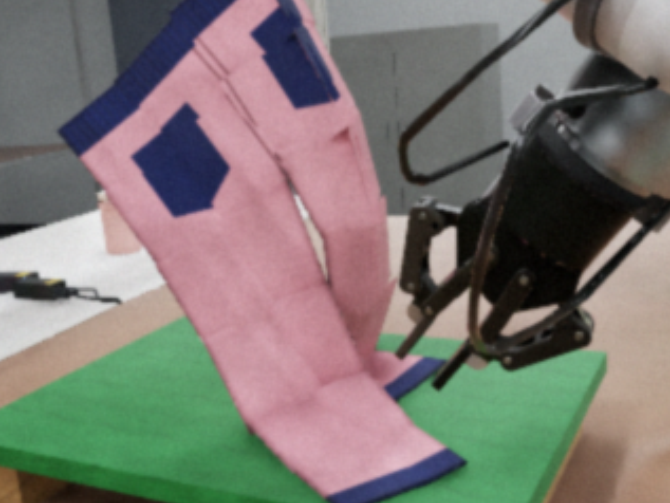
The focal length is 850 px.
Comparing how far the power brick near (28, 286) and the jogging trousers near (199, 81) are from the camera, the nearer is the jogging trousers.
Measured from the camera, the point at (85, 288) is 156.3 centimeters away.
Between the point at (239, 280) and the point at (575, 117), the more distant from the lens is the point at (239, 280).
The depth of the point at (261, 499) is 61.4 centimeters.
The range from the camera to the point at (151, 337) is 100.1 centimeters.
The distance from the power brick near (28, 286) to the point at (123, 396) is 78.8 centimeters.
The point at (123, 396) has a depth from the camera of 82.5 centimeters.
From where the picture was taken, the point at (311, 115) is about 72.5 centimeters away.
